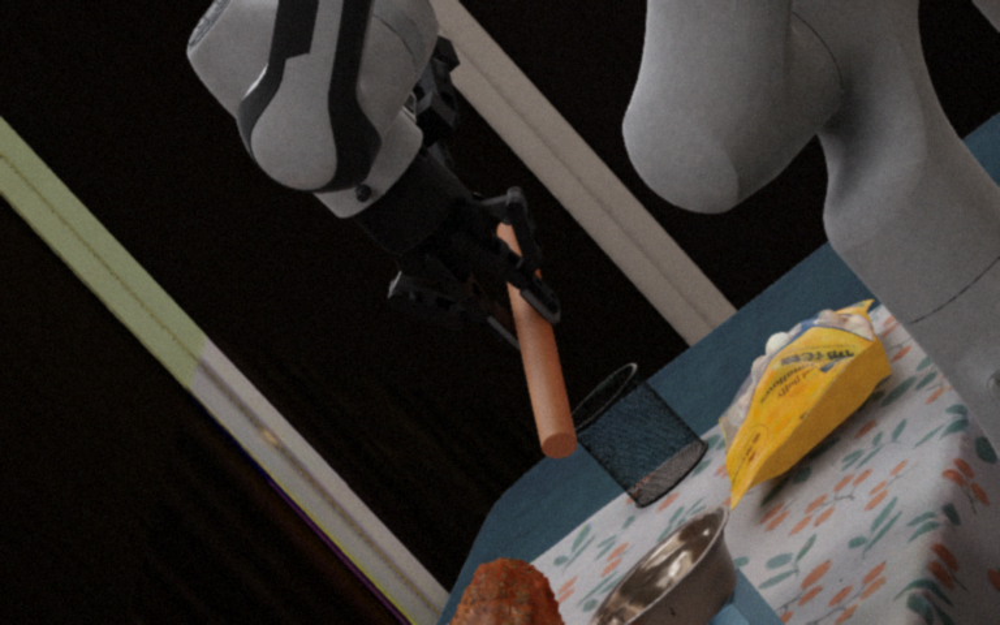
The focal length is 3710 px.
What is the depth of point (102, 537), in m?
3.650
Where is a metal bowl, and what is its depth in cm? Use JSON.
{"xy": [679, 581], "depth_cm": 251.7}
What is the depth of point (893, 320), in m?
3.141
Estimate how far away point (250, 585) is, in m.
3.679
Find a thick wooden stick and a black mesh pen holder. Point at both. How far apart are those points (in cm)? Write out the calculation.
Thick wooden stick: at (550, 406), depth ≈ 268.2 cm
Black mesh pen holder: at (680, 468), depth ≈ 326.5 cm
Gap in the image plane ≈ 14.0 cm
Depth gap = 326.5 − 268.2 = 58.3 cm
Total distance = √(gap in the image plane² + depth gap²) = √(14.0² + 58.3²) = 60.0 cm
